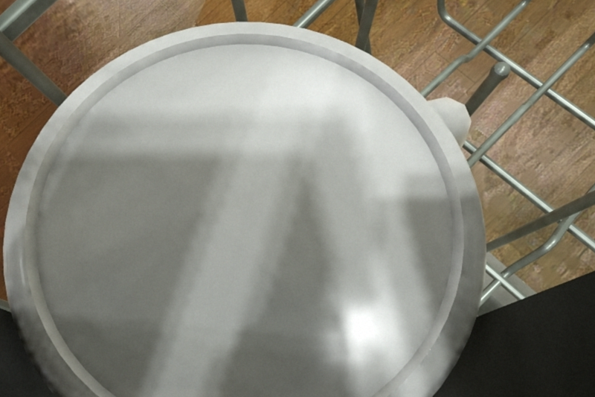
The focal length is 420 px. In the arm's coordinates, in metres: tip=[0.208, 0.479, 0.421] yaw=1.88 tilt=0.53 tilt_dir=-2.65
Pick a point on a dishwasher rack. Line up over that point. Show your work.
Dishwasher rack: at (567, 213)
Spot straight below the gripper: (286, 320)
Offset right in the image: about 0.084 m
Offset up in the image: about 0.036 m
Image right, in the arm's axes = (cos(yaw), sin(yaw)) = (cos(1.88), sin(1.88)) = (-0.304, 0.953)
Image up, in the arm's axes = (-sin(yaw), cos(yaw)) = (-0.953, -0.304)
Move = offset right * image right + offset up * image up = 0.084 * (-0.304, 0.953) + 0.036 * (-0.953, -0.304) = (-0.060, 0.069) m
Target = tip + move = (0.208, 0.479) + (-0.060, 0.069) = (0.148, 0.548) m
Length of the move = sqrt((-0.060)^2 + 0.069^2) = 0.091 m
Lined up to begin with (within 0.02 m)? 0.091 >= 0.02, so no
